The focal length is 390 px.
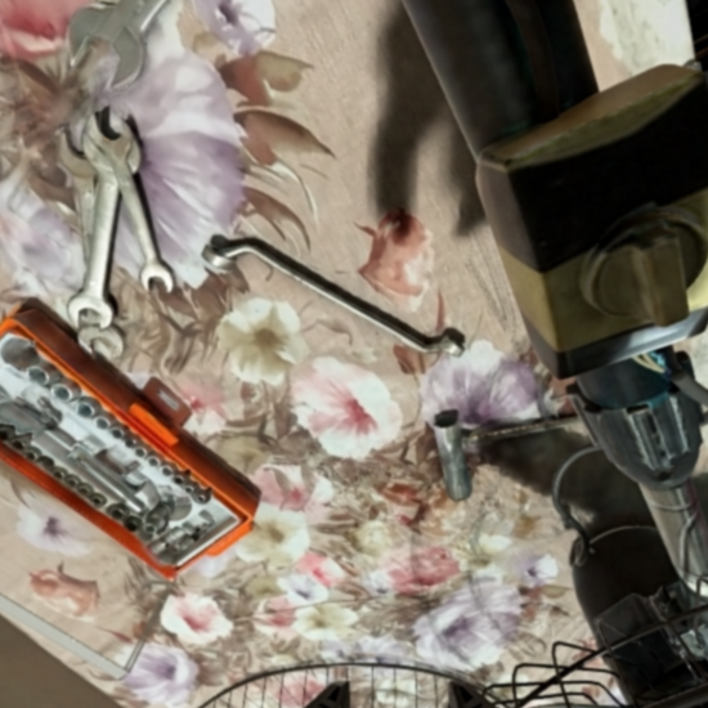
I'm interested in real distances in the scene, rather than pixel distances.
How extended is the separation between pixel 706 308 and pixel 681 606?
0.257 meters

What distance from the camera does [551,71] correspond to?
0.289 feet

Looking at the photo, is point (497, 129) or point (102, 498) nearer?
point (497, 129)

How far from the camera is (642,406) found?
137mm

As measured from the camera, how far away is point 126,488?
36.2cm

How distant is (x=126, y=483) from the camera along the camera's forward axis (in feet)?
1.208

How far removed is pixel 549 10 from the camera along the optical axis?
3.42 inches

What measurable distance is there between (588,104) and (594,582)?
408mm

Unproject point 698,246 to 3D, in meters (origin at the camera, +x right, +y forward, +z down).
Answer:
(0.079, 0.083, -0.025)

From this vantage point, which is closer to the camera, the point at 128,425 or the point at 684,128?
the point at 684,128

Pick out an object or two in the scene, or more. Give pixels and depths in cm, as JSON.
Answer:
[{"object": "offset ring spanner", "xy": [219, 255], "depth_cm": 28.7}]

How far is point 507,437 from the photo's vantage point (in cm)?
33.9

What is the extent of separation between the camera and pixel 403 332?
308 millimetres

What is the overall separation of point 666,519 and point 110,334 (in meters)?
0.389

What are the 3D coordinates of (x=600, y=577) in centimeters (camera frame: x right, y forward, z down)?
(22.9, 33.9, 20.6)

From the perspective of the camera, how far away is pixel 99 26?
10.07 inches

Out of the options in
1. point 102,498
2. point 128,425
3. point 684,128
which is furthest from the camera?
point 102,498

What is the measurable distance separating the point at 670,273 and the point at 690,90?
0.127 feet
